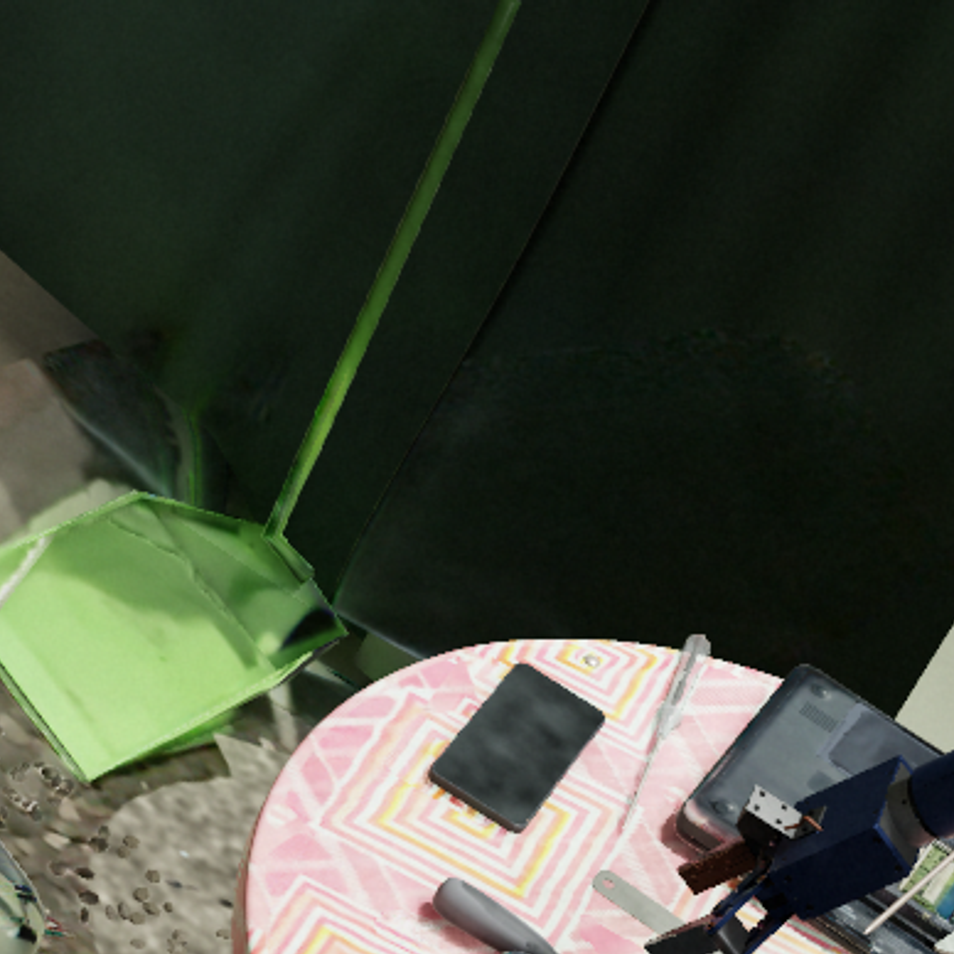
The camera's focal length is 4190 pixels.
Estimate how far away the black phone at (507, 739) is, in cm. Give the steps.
Physical size ≈ 7.2 cm
Edges: (474, 715), (560, 779)
Size in pixels = sqrt((560 - 474)^2 + (779 - 715)^2) = 107 px
Depth = focal length * physical size / size in pixels = 4190 * 7.2 / 107 = 281.9 cm
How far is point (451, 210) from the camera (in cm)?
376.6
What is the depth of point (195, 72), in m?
3.885
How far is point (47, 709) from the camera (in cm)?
371.2
